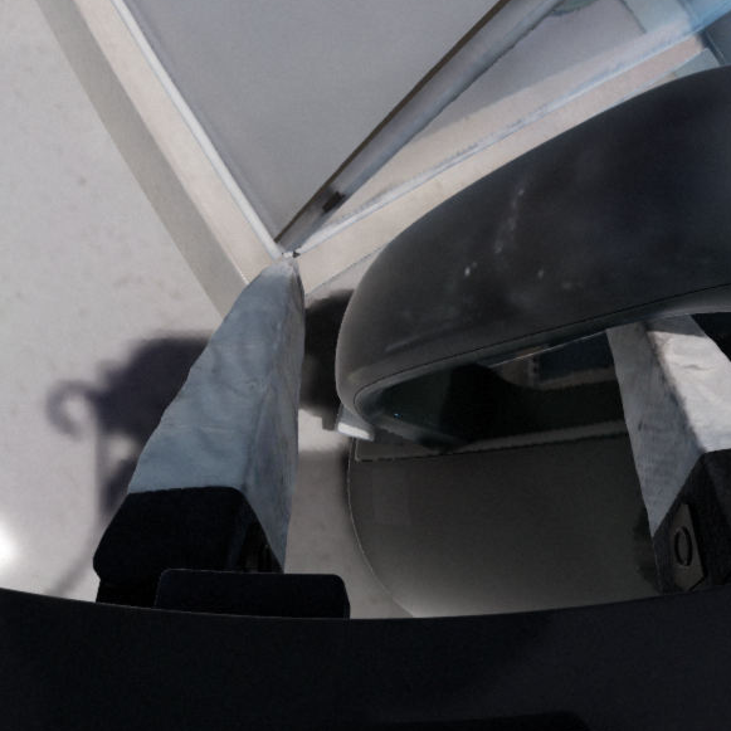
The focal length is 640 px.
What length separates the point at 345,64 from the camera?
139 mm

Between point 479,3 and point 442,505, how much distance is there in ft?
0.459

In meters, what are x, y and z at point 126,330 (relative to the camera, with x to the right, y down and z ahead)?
(-0.088, -0.012, 0.226)

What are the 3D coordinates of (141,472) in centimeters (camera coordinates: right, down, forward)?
(-2.8, 1.4, 7.7)

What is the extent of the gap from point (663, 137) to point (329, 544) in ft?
0.685

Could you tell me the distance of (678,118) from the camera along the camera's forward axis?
66 millimetres

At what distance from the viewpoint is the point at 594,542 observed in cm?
13.7

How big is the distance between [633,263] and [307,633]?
0.170ft

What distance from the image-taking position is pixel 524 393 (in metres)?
0.161

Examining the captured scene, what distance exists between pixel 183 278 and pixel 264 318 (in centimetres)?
14.7

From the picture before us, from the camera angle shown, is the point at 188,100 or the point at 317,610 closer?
the point at 317,610

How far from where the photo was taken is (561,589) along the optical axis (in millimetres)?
151

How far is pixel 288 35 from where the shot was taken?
147mm

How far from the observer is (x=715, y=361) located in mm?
85

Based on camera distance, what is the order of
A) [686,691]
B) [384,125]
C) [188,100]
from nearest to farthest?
[686,691] → [384,125] → [188,100]

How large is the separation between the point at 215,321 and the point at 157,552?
18.1 centimetres

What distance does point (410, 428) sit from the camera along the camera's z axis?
0.171 m

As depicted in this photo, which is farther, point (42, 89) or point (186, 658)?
point (42, 89)

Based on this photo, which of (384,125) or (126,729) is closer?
(126,729)

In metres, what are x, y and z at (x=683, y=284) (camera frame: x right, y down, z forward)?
(0.036, -0.009, 0.066)

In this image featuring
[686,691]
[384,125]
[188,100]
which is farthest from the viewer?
[188,100]

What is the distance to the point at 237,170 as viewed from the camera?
20.6cm

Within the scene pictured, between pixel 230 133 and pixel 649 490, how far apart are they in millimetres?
166
